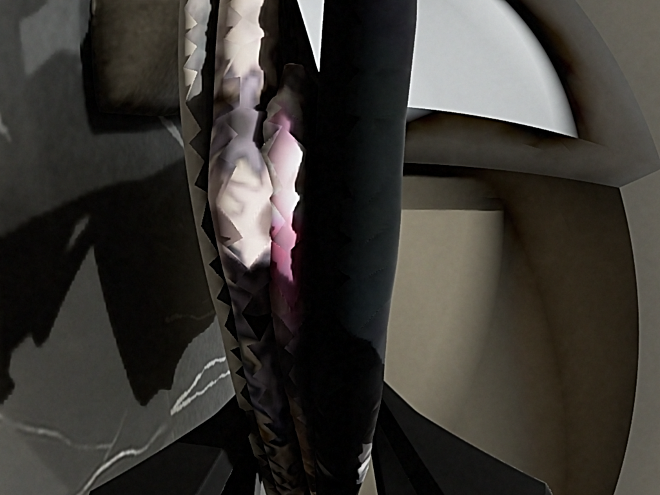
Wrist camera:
Q: Is the distance from the camera to the surface at 155,397 greater than the distance to the surface at 521,310? Answer in JSON.
A: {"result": false}
Q: How far is the surface at 446,398 away from the surface at 521,310? I need it in feet. A rough figure will do. Answer in JSON.
A: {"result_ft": 2}
Q: What distance separates the surface at 514,456 from the camera? I need it in feet. A rough figure will do. Answer in JSON.
A: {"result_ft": 4}
